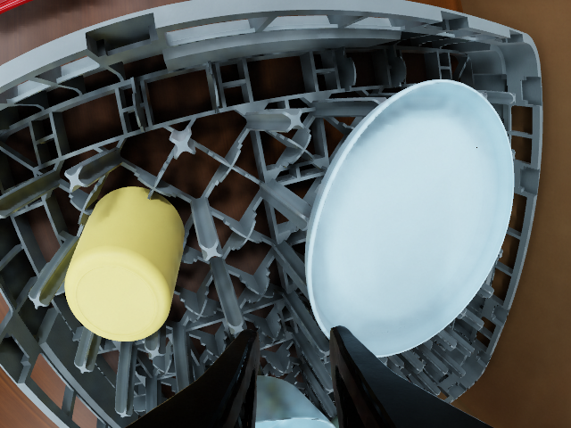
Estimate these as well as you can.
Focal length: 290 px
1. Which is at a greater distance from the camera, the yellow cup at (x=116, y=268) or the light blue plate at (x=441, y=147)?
The light blue plate
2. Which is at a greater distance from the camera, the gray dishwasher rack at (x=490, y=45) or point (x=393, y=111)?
The gray dishwasher rack at (x=490, y=45)
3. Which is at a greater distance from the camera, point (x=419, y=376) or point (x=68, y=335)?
Point (x=419, y=376)
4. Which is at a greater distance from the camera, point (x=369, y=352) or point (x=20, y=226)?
Point (x=20, y=226)
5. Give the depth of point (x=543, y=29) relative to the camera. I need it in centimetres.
Roughly 16.5 cm
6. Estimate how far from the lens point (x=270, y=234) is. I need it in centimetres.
Roughly 25.1 cm
